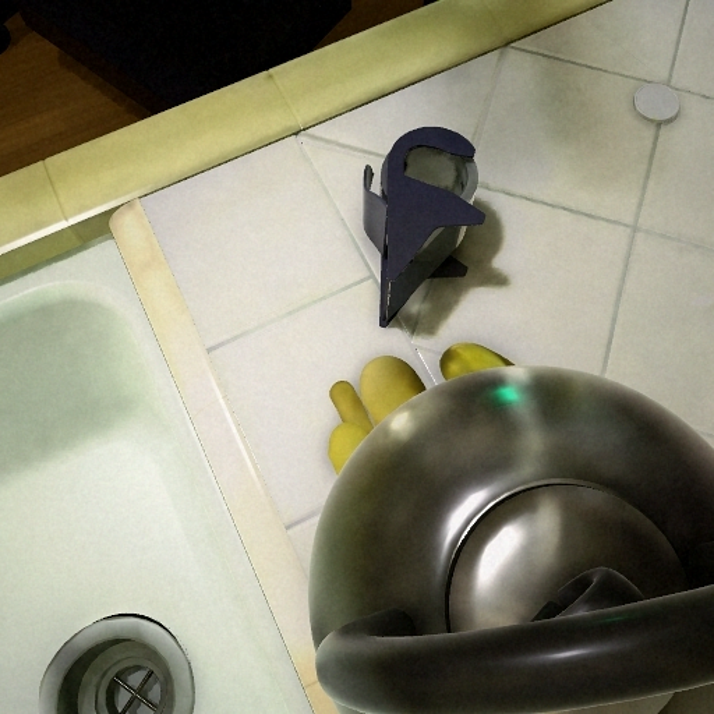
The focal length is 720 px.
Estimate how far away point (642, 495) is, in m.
0.236
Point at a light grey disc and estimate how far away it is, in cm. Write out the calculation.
Location: (660, 106)
Endpoints: (633, 103), (680, 103)
Size in the image = 680 - 633 = 47 px
True size ≈ 2.9 cm
Depth = focal length · true size / size in the image = 720 · 2.9 / 47 = 44.4 cm
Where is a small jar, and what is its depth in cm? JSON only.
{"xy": [435, 195], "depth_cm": 37.2}
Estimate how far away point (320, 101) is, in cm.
45.9
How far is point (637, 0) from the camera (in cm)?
48.6
